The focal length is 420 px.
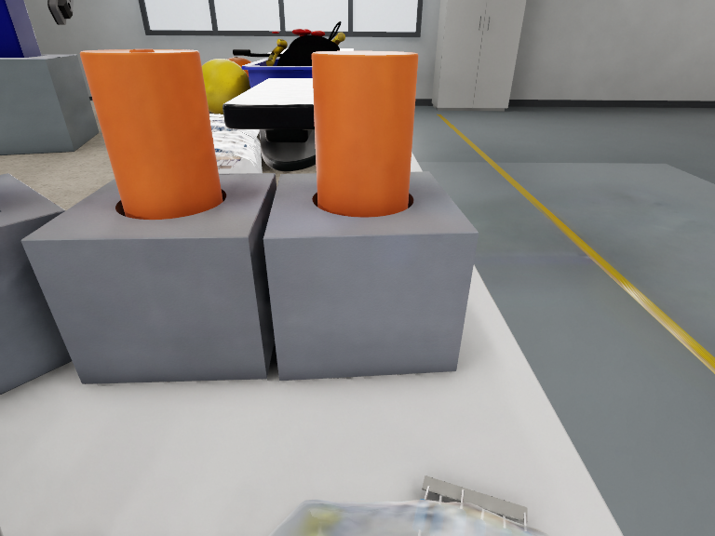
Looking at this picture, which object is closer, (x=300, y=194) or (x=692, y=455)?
(x=300, y=194)

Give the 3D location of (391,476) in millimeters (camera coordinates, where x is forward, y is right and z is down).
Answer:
(162, 13, 81)

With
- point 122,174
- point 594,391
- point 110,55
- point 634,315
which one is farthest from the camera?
point 634,315

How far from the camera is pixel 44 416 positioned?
0.186 meters

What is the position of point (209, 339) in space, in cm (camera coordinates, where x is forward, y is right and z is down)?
(19.2, -6.8, 3.3)

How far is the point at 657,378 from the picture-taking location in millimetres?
1190

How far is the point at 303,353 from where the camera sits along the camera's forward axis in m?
0.197

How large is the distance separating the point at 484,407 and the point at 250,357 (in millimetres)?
111

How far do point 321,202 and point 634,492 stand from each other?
1053 millimetres

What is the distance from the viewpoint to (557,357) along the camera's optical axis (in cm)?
126.3

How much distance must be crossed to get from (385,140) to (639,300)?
1.718 metres

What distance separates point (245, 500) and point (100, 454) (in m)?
0.066

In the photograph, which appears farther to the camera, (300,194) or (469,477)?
(300,194)

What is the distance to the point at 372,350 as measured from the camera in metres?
0.200

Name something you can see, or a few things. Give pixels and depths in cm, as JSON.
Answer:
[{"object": "orange cylinder", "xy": [355, 107], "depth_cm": 16.7}, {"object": "grey holder", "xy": [395, 308], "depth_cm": 18.9}]

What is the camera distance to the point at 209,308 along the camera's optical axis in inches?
7.22

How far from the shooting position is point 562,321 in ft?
4.671

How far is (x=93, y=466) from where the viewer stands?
0.164 metres
